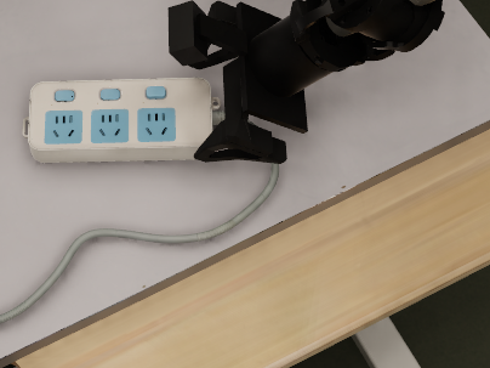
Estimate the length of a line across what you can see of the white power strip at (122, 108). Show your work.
Real size ~ 7.6 cm
Edge pixels: (122, 78), (124, 161)
Apparent size = sqrt((124 - 122)**2 + (161 - 78)**2) = 83 px
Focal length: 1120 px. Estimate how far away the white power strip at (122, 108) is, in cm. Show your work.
Depth = focal length * real size / apparent size = 1120 * 7.6 / 83 = 102.6 cm
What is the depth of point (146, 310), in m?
0.97
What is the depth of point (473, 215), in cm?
98.9
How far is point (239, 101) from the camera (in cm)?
90.6
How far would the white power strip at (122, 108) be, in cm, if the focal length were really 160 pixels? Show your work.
Depth = focal length * real size / apparent size = 160 * 7.6 / 83 = 14.7 cm
